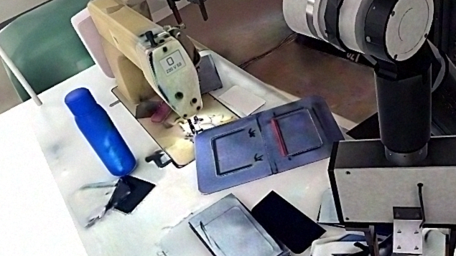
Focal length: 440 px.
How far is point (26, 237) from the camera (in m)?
0.88
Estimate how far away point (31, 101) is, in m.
1.31
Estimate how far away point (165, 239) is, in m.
0.77
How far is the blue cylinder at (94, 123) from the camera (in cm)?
86.7
